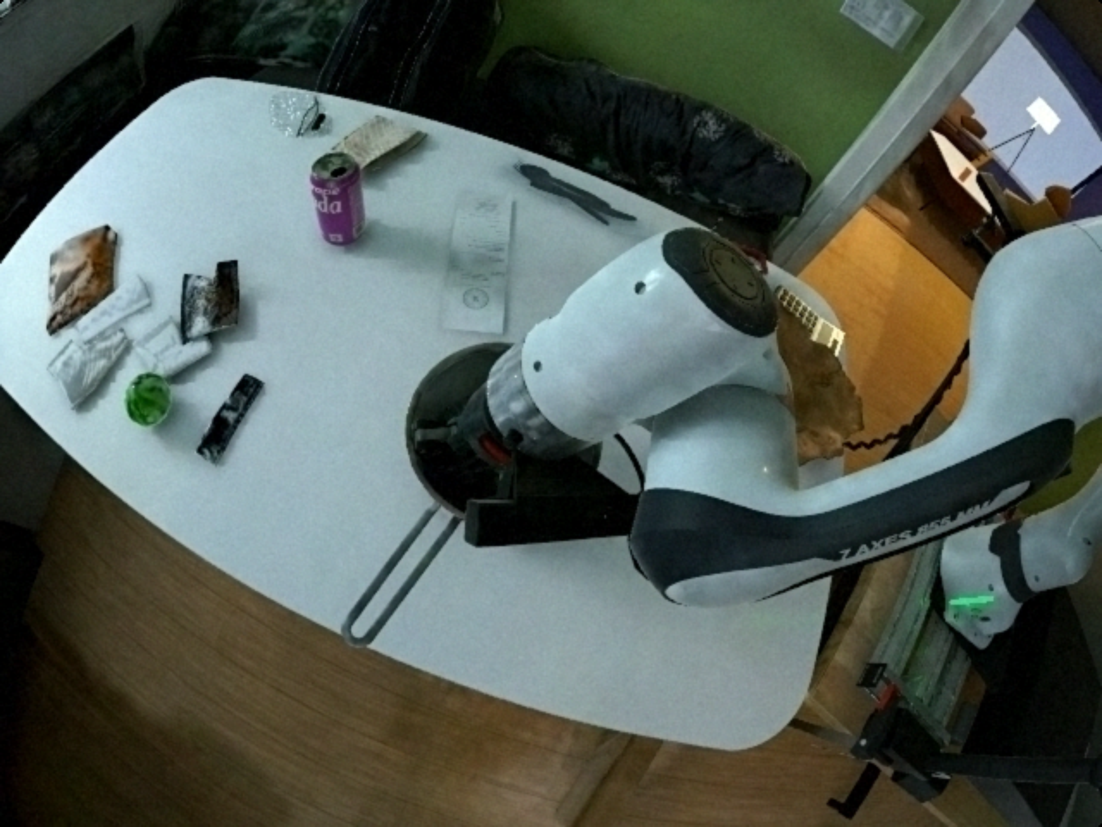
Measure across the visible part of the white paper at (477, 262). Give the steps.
Actual size ~ 8.1 cm
Edges: (447, 259), (507, 265)
Size in pixels = sqrt((507 - 447)**2 + (265 - 259)**2) = 60 px
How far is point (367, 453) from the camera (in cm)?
47.9
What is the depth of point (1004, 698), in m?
0.448
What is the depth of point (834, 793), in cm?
104.2
